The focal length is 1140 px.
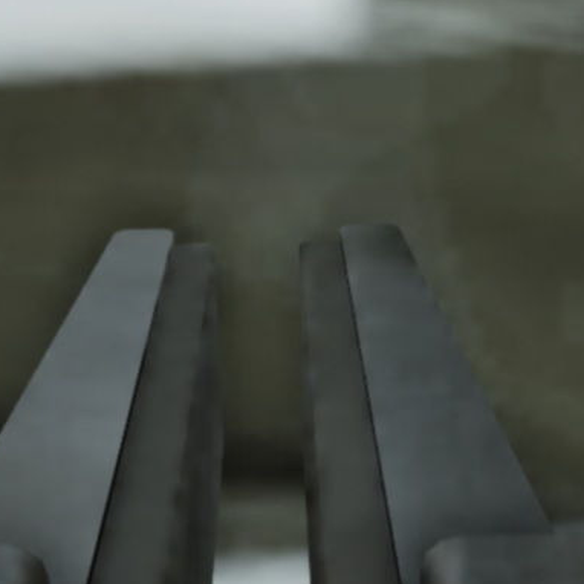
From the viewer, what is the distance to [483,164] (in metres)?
0.118

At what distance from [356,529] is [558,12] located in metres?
0.082

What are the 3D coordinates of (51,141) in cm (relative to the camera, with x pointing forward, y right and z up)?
(10.4, -2.2, 1.4)

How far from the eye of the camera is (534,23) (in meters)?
0.116

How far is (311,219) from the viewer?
0.113 m

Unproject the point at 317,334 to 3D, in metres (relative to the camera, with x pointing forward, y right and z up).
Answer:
(0.068, 0.002, -0.003)

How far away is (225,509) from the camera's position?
117 millimetres

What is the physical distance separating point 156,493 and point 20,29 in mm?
63

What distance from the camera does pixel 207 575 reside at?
0.226 feet

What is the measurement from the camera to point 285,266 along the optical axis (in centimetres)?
11.3

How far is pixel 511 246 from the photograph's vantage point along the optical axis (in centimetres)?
11.9

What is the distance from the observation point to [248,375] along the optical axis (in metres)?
0.114

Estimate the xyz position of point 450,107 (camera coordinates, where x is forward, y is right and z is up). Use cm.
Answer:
(11.6, 1.6, 1.9)

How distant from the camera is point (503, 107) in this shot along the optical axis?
4.61 inches
